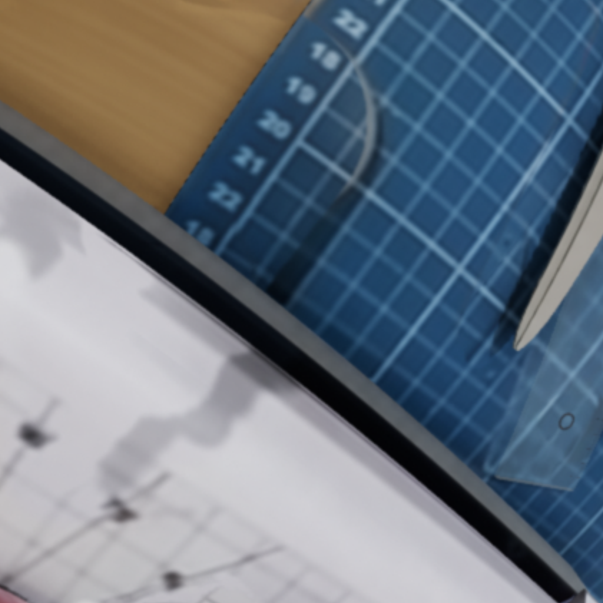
Query: Which one is less deep in the scene, point <185, 45> or point <25, 158>? Tell me briefly.
Result: Pretty sure it's point <25, 158>.
Query: distance camera point <234, 477>
(Unit: centimeters) Tell me briefly.
Result: About 9.2cm.
Query: Are the camera and point <436, 398> more than 9cm apart? Yes or no?
Result: Yes.
Query: Need depth of point <171, 7> from the camera. (Unit: centimeters) Tell me briefly.
Result: Approximately 13.0cm.
Query: Estimate the distance from the camera to point <95, 96>. (Unit: centimeters) Tell me briefly.
Result: I'd say 13.2cm.
Query: Guess how far point <158, 186> is from the lens. (Unit: centimeters) Tell me briefly.
Result: Somewhere near 14.0cm.
